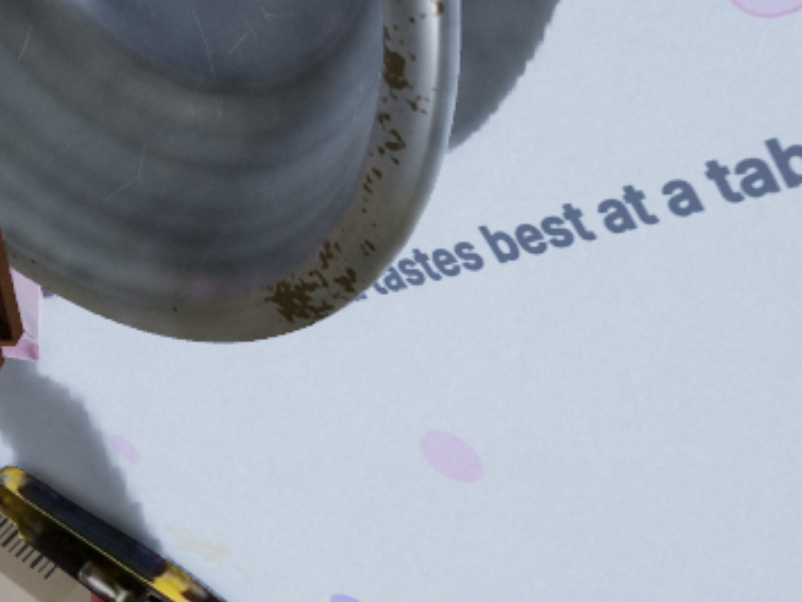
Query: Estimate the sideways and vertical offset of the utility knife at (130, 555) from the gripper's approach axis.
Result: Left 5.3 inches, down 12.0 inches
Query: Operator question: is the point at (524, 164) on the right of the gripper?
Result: Yes
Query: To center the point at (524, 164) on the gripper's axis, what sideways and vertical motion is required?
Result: Right 0.8 inches, down 1.8 inches
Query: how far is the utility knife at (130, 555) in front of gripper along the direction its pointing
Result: Approximately 8.9 inches
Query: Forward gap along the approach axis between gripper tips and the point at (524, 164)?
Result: Approximately 4.5 inches
